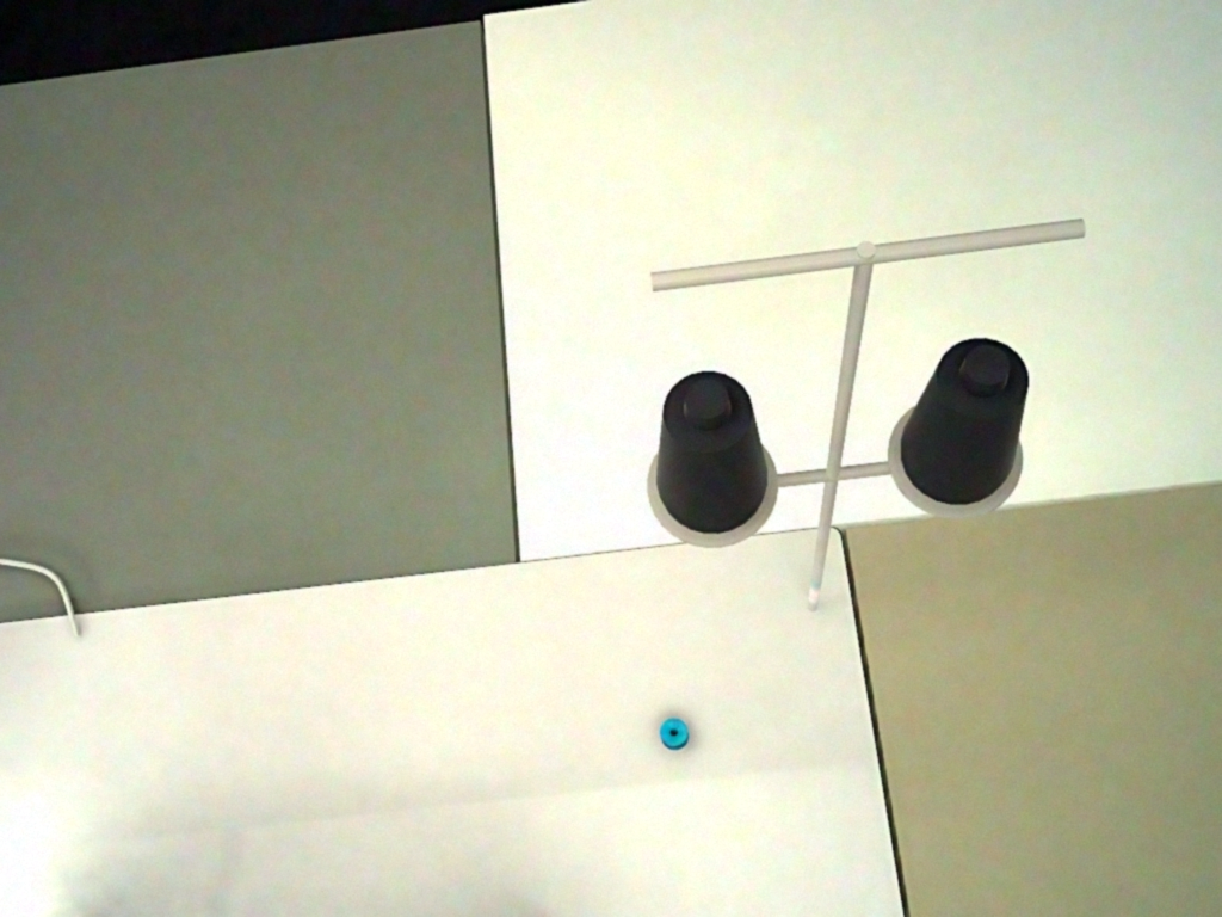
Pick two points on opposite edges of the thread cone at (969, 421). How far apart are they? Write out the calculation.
Real size ~ 5.6 cm
Edges: (915, 408), (1019, 433)
Size in the image = sqrt((1019 - 915)**2 + (433 - 408)**2) = 107 px
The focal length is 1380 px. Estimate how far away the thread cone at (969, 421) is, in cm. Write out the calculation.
Depth = focal length * real size / size in the image = 1380 * 5.6 / 107 = 72.2 cm
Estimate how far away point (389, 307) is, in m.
1.195
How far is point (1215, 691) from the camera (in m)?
0.999
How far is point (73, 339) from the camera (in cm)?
121.2
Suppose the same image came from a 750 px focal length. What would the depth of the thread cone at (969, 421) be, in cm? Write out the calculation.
Depth = focal length * real size / size in the image = 750 * 5.6 / 107 = 39.3 cm
